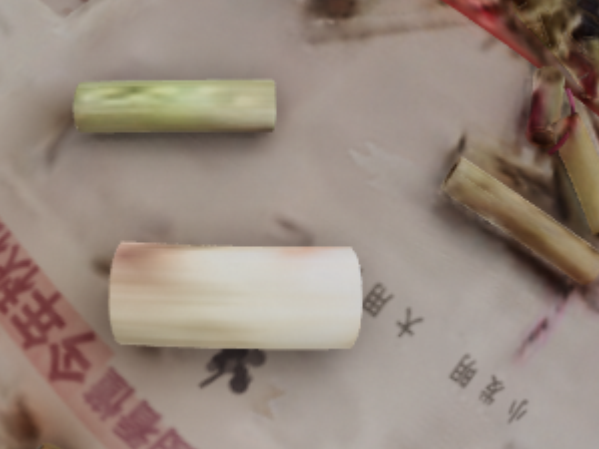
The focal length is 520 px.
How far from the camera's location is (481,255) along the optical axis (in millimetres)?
176

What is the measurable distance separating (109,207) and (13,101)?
6.1 cm

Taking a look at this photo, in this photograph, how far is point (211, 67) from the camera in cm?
18.5

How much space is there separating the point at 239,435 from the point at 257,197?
78 millimetres

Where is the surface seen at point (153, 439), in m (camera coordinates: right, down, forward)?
(-0.044, 0.067, 0.146)

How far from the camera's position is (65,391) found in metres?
0.146

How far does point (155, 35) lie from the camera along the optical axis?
187 millimetres

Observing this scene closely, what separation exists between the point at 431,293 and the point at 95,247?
11.2 centimetres

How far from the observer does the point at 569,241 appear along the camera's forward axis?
6.54 inches

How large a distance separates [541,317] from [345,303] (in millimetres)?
84

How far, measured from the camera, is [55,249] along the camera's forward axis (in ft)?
0.521

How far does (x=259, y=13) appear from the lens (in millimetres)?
195

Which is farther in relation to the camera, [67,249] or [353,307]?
[67,249]

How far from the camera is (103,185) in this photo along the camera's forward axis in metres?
0.167

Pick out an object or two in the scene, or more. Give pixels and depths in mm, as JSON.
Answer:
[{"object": "fat reed tube", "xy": [321, 289], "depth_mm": 136}, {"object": "reed tubes", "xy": [567, 253], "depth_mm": 166}]

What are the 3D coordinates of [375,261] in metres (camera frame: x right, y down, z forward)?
(0.025, 0.012, 0.171)

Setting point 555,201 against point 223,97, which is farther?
point 555,201

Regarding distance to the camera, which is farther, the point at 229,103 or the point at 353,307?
the point at 229,103
